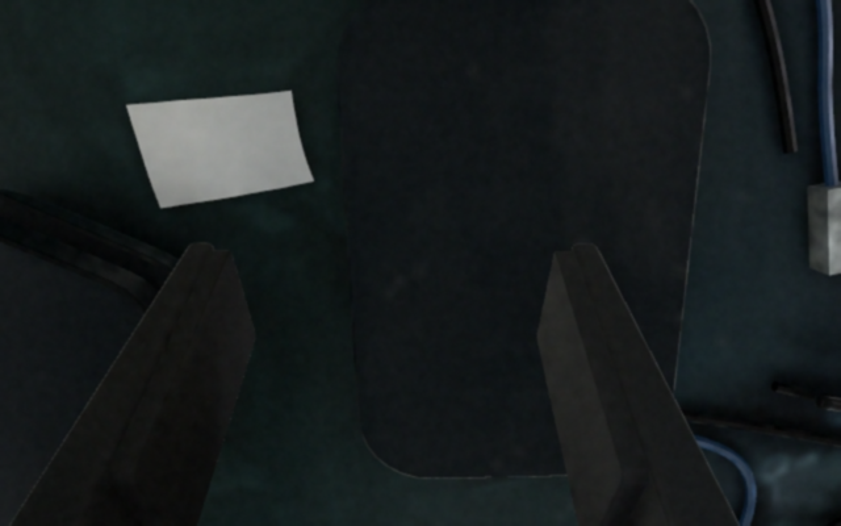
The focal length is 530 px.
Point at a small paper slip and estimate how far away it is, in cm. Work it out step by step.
Position in the image: (203, 137)
Opposite edges: (142, 156), (298, 132)
Apparent size = √((298 - 142)² + (156 - 132)²) = 158 px
True size ≈ 6.5 cm
Depth = focal length · true size / apparent size = 530 · 6.5 / 158 = 21.8 cm
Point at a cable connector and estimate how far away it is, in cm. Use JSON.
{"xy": [824, 207], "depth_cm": 21.4}
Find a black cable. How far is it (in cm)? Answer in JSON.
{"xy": [766, 15], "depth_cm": 20.0}
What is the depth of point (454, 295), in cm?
17.3
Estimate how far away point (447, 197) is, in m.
0.17
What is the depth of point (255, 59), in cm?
20.9
